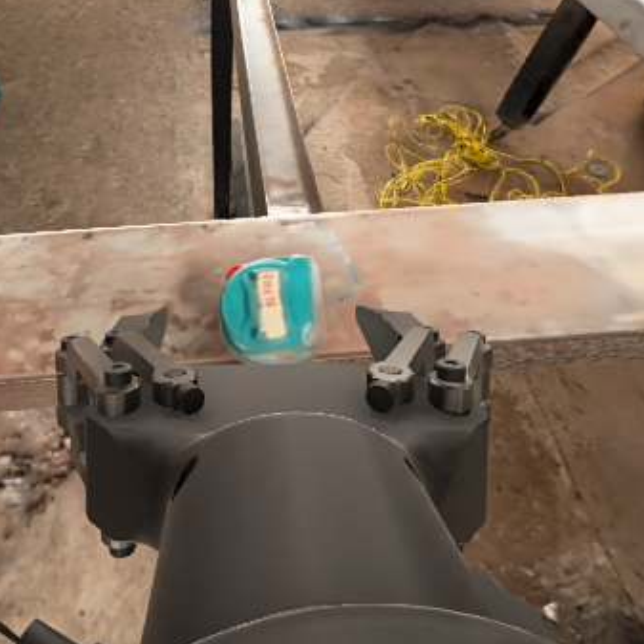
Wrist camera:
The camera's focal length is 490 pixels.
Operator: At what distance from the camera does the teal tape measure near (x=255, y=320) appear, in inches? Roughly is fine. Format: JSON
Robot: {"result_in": 10}
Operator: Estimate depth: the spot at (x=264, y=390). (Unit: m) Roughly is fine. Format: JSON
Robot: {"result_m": 0.13}
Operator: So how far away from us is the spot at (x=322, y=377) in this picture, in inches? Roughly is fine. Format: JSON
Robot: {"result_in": 5}
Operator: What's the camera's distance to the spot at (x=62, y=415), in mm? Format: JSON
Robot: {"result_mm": 148}
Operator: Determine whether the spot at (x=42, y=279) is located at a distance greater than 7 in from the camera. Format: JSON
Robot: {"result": true}
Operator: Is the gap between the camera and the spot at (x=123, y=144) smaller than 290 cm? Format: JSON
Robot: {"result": true}
